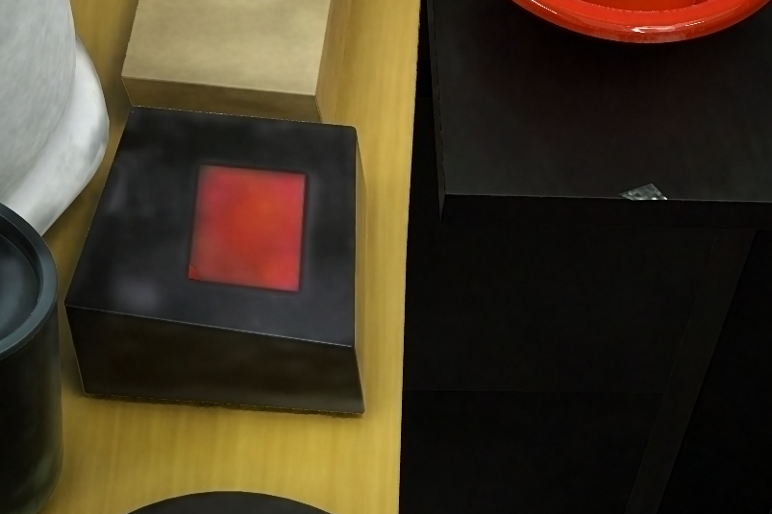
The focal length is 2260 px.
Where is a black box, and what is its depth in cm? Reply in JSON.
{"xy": [244, 230], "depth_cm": 93.1}
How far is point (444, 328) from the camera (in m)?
1.926
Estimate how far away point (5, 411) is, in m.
0.827
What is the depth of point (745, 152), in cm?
109.8
